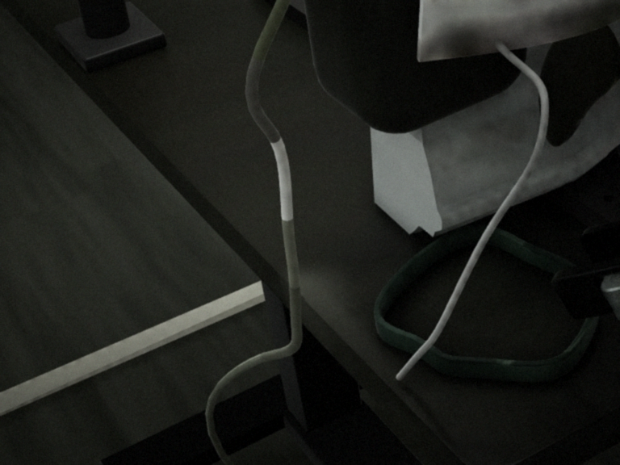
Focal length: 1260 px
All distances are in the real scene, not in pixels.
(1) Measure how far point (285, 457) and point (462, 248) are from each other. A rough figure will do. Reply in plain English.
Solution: Roughly 119 cm.
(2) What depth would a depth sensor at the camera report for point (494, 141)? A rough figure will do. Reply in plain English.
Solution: Its depth is about 62 cm.
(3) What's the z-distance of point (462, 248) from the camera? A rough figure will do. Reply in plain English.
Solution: About 64 cm from the camera.
